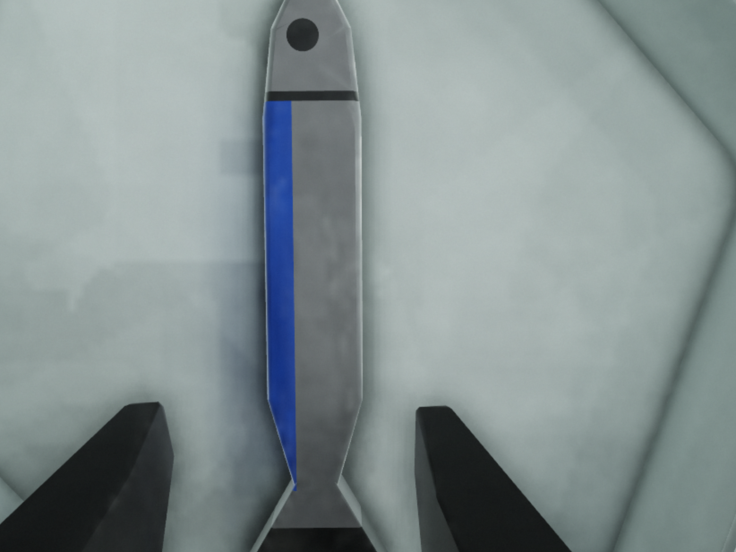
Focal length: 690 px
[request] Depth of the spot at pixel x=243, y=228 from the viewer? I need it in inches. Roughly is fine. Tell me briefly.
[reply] That's 4 inches.
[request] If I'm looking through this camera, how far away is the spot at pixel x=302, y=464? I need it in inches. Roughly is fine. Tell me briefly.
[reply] I'd say 4 inches.
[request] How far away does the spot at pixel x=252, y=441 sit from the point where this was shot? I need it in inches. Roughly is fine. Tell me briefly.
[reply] Roughly 4 inches.
